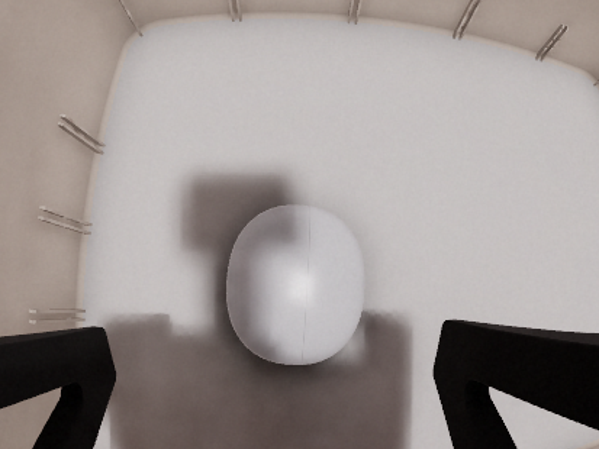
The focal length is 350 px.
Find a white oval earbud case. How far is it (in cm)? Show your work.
Location: (279, 262)
Endpoints: (295, 205), (295, 364)
Span in pixels = 364 − 205 = 159 px
Physical span ≈ 5.4 cm
Distance from the camera = focal length × physical span ÷ span in pixels = 350 × 5.4 ÷ 159 = 11.9 cm
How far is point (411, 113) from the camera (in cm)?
14.6
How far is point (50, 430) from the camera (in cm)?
4.8
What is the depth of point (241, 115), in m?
0.146
